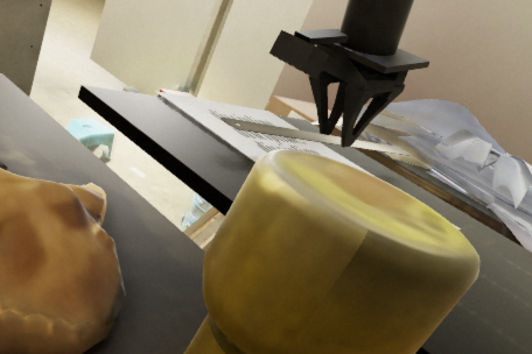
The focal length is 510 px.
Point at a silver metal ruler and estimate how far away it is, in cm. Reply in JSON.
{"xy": [321, 137], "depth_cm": 53.5}
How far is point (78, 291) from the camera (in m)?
0.19
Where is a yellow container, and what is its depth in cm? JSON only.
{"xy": [375, 278], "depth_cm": 11.6}
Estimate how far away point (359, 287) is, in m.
0.12
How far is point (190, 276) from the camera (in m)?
0.27
